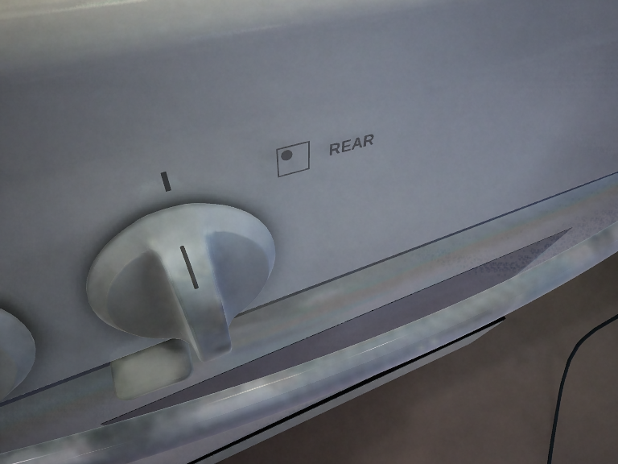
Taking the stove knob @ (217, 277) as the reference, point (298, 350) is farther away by 18.2 cm.
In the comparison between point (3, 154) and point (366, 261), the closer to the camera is point (3, 154).
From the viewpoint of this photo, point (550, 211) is 29.2 cm away.
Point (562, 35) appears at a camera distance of 13.6 cm.
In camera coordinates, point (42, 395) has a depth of 17.5 cm.
